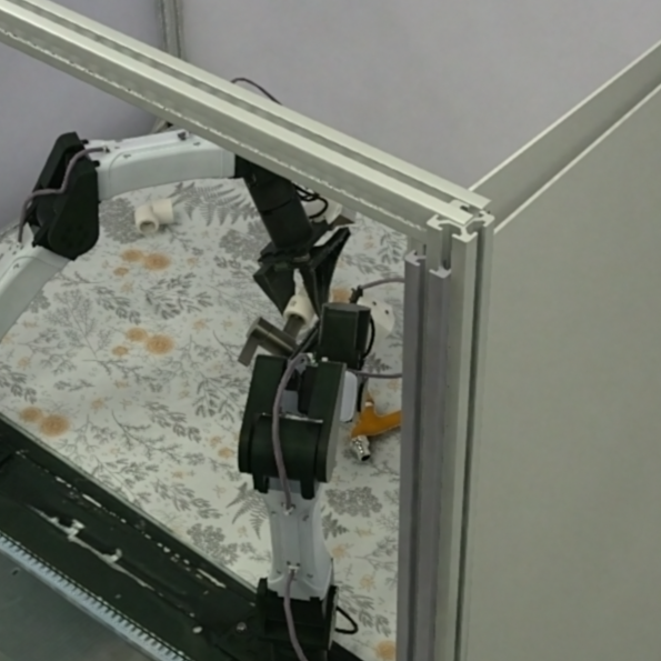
Input: How far away does the grey metal faucet located at (282,342) sit from the point where this was shot? Give it in meters. Return JSON.
Output: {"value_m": 2.23}
Input: What's the depth of the orange water faucet located at (373,424) in this frame? Give it in meters. Return JSON.
Output: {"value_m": 2.27}
Input: distance from camera to the spot at pixel (99,570)? Give it in meters. Return JSON.
Output: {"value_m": 2.11}
